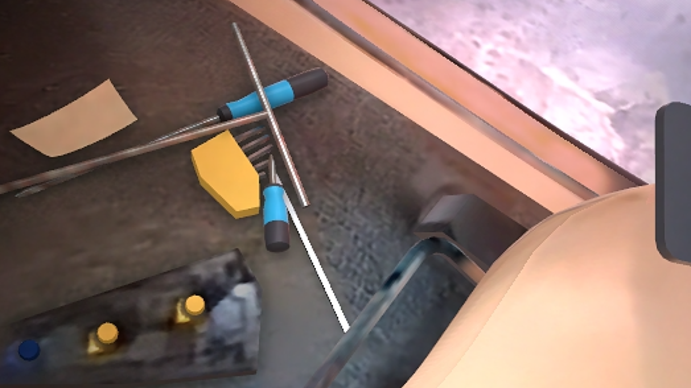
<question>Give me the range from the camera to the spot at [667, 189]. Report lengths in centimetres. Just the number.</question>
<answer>36.9</answer>
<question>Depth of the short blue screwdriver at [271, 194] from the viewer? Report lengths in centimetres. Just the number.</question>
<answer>75.4</answer>
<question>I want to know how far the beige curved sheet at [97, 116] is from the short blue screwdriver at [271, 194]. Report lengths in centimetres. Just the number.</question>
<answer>16.4</answer>
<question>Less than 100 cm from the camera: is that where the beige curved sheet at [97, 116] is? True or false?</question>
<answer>True</answer>
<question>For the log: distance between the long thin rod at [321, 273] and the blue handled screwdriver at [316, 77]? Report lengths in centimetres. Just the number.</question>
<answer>18.6</answer>
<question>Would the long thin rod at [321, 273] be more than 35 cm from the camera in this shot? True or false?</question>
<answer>True</answer>
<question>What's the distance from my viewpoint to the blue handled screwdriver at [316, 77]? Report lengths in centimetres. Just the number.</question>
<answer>81.7</answer>
